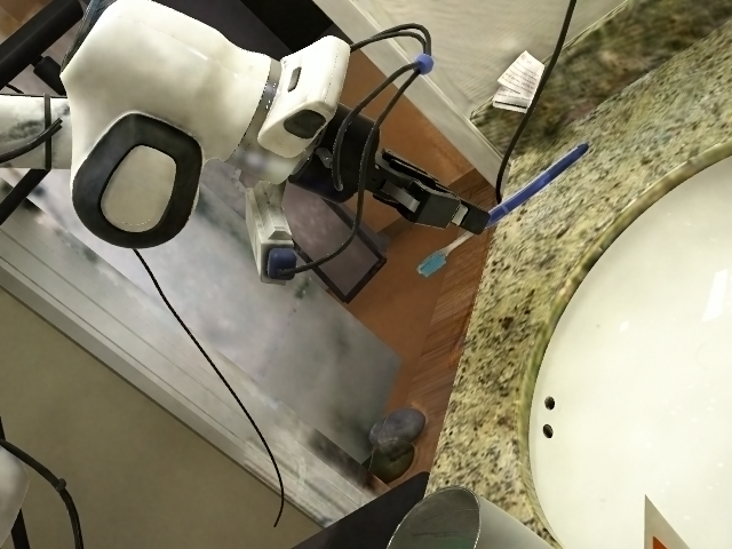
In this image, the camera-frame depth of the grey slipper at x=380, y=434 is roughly 255.5cm.
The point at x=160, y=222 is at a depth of 60.7cm.
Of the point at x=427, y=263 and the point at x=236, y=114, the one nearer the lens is the point at x=236, y=114.
